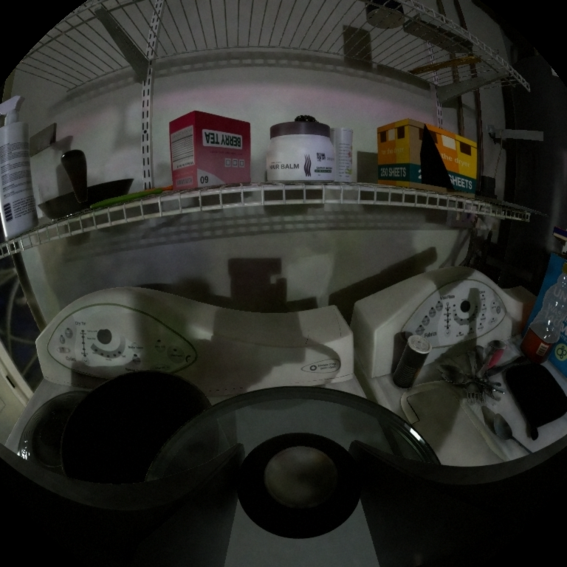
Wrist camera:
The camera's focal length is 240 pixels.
tool-frame move to the black frying pan at [77, 165]:
left: 22.4 centimetres, up: 17.8 centimetres, forward: 12.5 centimetres
fingertips to the white jar at [284, 153] along approach axis:
25.3 centimetres
required lateral move for the red box at [193, 157]:
left
the white jar at [284, 153] offset left or right of the fingertips:
left: 0.4 centimetres
